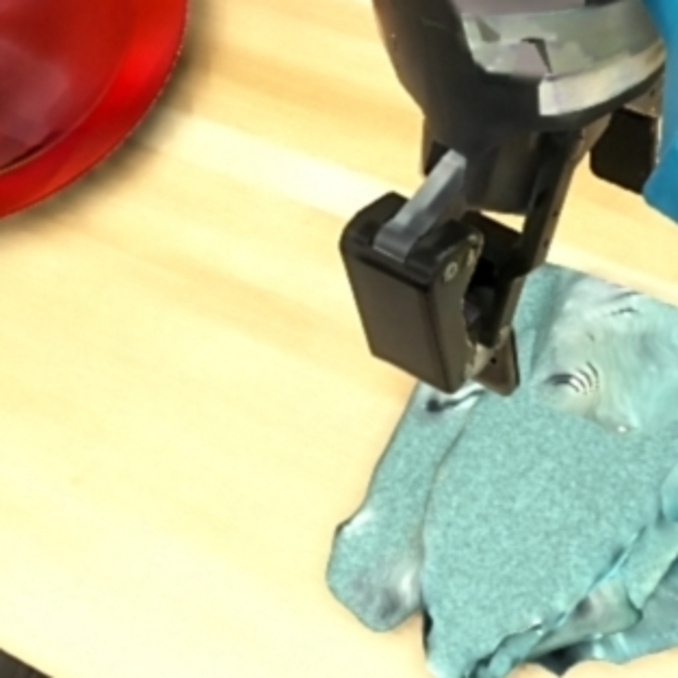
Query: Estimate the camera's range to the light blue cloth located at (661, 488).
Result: The camera is 0.525 meters from the light blue cloth located at (661, 488).
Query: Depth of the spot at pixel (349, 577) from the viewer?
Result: Somewhere near 0.543 meters.
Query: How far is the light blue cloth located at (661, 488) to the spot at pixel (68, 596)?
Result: roughly 0.272 meters
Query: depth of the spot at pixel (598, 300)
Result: It's about 0.569 meters away.
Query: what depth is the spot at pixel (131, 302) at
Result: It's about 0.642 meters away.
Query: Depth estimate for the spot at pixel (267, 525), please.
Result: Somewhere near 0.569 meters.
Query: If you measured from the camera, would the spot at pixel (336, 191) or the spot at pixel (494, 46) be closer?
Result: It's the spot at pixel (494, 46).
